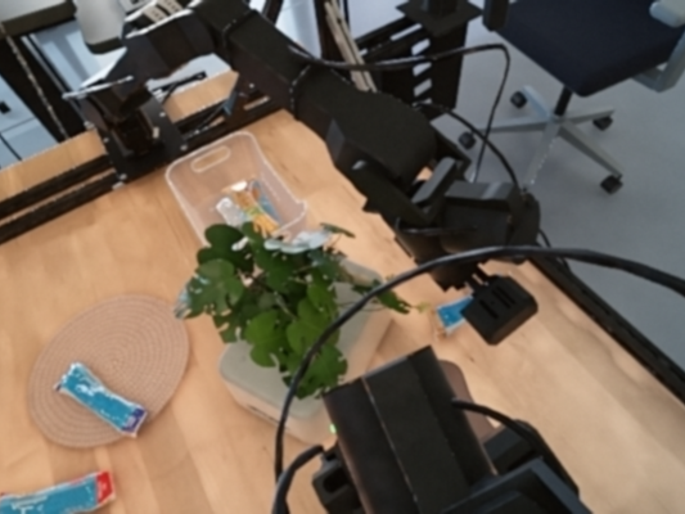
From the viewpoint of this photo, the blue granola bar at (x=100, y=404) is 494 millimeters away.
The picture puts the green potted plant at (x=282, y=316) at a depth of 364 millimeters.
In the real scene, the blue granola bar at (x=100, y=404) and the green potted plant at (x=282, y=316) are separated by 285 millimeters, point to point.
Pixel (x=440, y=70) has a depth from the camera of 971 millimeters.
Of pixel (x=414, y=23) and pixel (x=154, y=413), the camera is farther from pixel (x=414, y=23).
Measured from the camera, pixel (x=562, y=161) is 1823 millimeters away.
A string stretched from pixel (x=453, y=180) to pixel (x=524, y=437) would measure 229 millimeters.
